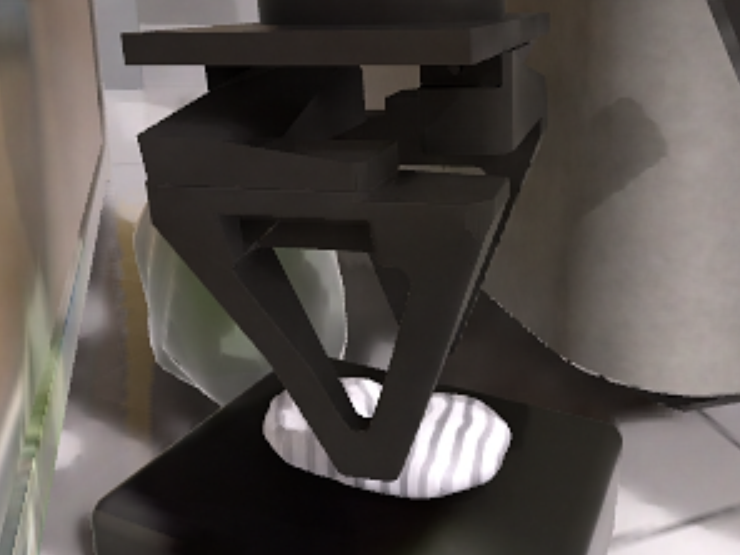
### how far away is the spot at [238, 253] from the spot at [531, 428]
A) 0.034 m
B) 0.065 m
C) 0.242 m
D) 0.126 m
D)

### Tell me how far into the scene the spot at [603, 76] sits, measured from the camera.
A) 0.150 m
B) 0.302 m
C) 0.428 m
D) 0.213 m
D)

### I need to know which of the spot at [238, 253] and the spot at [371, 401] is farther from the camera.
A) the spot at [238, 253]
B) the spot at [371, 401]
B)

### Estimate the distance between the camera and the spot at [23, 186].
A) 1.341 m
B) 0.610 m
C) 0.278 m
C)

